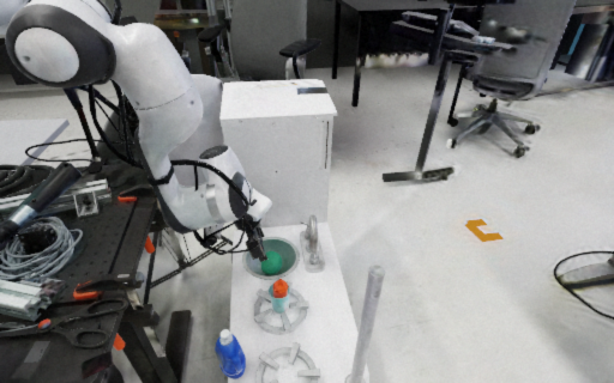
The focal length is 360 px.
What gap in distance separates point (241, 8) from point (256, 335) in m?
1.659

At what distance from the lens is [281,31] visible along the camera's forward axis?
1.863 metres

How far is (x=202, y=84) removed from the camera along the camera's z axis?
3.439ft

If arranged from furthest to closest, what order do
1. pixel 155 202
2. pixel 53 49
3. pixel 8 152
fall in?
pixel 8 152
pixel 155 202
pixel 53 49

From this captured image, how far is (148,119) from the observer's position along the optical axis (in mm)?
590

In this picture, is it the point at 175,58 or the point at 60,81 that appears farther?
the point at 175,58

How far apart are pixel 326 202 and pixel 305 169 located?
148 mm

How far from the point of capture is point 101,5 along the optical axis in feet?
1.870

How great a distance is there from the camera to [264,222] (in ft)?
3.701

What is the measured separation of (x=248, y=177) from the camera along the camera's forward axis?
101.9 cm

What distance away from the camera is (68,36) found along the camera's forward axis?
0.450 meters

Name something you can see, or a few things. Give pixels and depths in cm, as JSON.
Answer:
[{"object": "black scissors", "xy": [72, 338], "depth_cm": 55.6}, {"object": "chair", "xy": [450, 145], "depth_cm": 242.7}, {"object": "black cylindrical handle", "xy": [49, 193], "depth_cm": 73.2}, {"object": "blue bottle", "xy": [235, 369], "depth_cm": 72.7}, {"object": "coiled grey cable", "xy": [12, 245], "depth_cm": 68.0}]

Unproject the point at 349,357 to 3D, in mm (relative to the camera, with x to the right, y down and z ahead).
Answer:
(95, 372, 805)

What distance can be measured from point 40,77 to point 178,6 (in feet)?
6.359

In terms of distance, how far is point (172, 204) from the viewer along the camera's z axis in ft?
2.406

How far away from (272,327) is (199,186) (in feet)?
1.230

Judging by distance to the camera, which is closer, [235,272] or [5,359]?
[5,359]

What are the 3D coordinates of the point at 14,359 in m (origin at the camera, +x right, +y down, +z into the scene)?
(-0.438, 0.253, 0.539)
